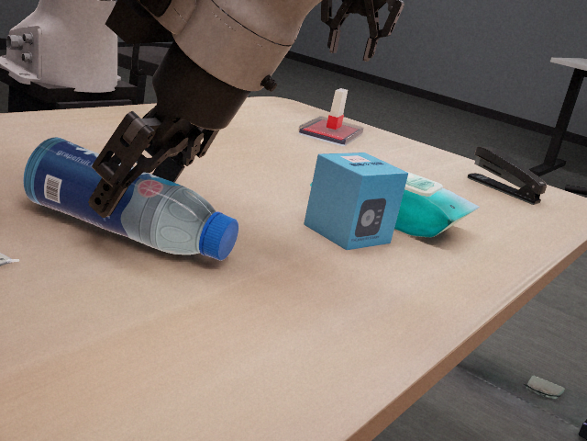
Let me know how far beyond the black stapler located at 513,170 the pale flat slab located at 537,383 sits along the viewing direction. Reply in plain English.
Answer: I'd say 92.1 centimetres.
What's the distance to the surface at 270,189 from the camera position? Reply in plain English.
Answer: Maybe 84.7 centimetres.
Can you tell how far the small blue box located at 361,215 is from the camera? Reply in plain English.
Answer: Close to 70.2 centimetres.
